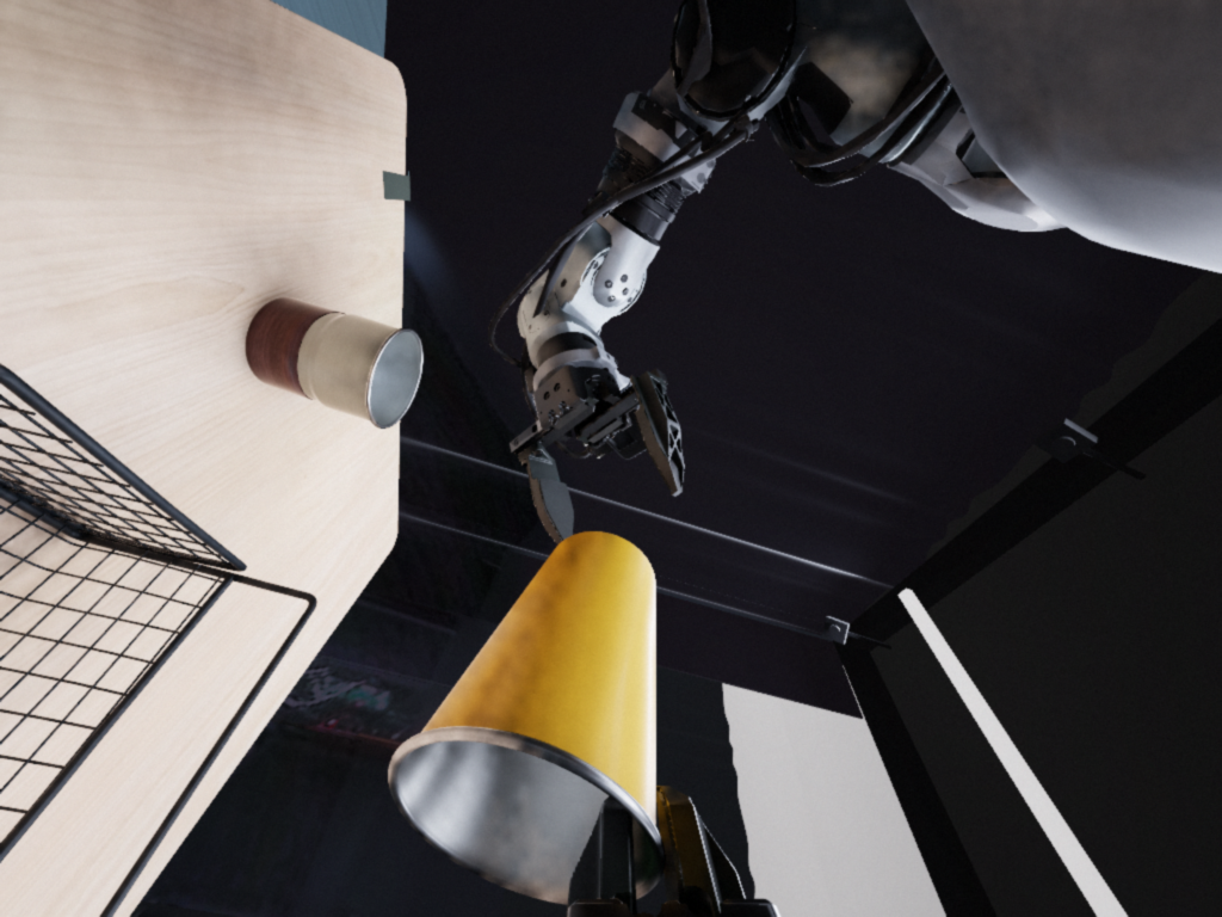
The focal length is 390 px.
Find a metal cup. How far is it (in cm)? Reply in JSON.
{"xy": [537, 805], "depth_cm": 15.0}
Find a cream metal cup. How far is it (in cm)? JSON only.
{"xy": [276, 352], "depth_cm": 25.6}
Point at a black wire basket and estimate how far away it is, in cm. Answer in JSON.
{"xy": [29, 503], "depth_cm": 17.2}
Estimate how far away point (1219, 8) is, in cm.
7.8
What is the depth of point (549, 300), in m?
0.291
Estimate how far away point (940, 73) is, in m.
0.172
